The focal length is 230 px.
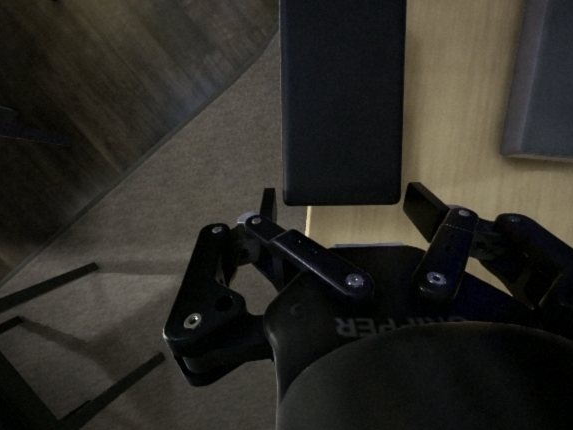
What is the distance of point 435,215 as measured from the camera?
0.403ft

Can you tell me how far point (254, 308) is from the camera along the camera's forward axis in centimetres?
99.0

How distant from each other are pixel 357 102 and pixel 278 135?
2.629ft

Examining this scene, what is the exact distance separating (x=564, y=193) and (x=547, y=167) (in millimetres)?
26

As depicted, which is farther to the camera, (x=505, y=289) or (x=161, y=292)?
(x=161, y=292)

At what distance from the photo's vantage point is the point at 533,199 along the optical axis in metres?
0.192

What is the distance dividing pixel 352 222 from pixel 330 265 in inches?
4.77

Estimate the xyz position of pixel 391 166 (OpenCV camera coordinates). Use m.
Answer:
(0.064, -0.030, 0.142)

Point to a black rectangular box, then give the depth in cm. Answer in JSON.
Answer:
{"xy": [322, 160], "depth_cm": 14.2}

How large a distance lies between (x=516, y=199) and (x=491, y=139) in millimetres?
54

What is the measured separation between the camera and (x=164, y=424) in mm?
1060

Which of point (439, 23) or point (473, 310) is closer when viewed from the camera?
point (473, 310)

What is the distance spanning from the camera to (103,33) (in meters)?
0.853

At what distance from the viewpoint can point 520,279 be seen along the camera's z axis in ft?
0.322

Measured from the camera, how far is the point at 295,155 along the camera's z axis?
14.2 cm

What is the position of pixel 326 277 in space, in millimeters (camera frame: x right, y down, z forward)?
(13, 20, 77)

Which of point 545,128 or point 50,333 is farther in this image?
point 50,333

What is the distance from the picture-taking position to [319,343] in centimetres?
6.5
